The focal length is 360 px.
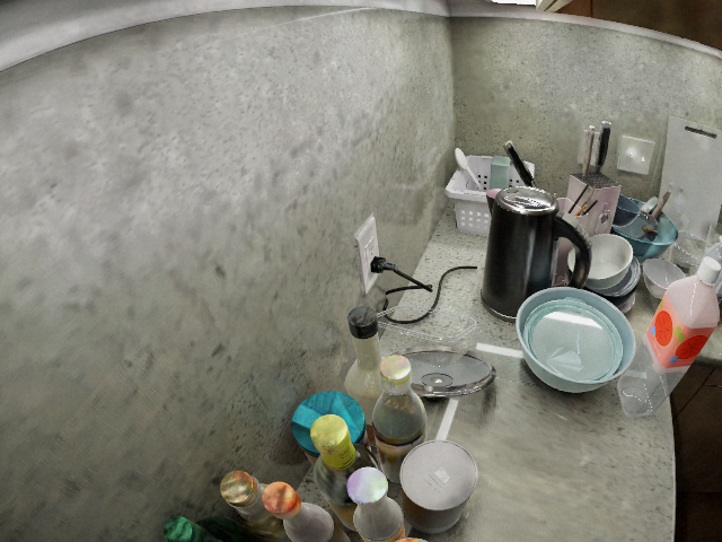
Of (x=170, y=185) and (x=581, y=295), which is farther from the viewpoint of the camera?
(x=581, y=295)

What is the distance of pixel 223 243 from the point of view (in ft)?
0.942

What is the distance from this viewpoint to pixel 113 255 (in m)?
0.193

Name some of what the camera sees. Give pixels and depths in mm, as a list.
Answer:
- electric kettle [529, 239]: 586 mm
- sauce bottle [408, 417]: 365 mm
- round canister [441, 479]: 342 mm
- light blue bowl [626, 333]: 510 mm

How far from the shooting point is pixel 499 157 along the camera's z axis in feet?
3.390

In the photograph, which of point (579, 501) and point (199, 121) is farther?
point (579, 501)

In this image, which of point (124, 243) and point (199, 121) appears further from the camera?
point (199, 121)

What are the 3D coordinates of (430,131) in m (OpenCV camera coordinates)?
(0.168, -0.338, 0.820)

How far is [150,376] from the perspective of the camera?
23.0cm

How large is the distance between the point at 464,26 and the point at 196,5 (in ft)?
3.124

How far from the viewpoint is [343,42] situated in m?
0.395

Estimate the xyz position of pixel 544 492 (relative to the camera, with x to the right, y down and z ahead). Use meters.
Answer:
(0.268, 0.324, 0.410)

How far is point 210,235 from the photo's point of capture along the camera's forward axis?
27.1 centimetres

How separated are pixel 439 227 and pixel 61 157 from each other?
3.152 ft

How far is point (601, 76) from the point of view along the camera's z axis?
77.5 cm

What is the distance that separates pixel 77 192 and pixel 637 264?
0.880 meters

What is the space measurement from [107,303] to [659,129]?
1295mm

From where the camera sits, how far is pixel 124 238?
7.83 inches
